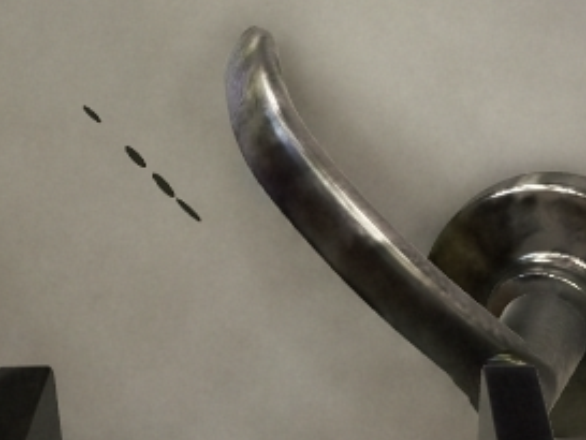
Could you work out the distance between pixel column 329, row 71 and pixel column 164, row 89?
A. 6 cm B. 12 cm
A. 6 cm
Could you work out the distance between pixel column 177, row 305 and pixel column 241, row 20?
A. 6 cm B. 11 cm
B. 11 cm
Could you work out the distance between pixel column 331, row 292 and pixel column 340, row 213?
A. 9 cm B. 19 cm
A. 9 cm
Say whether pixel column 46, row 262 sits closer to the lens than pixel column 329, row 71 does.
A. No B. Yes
A. No
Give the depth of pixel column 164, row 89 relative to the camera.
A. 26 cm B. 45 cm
B. 45 cm
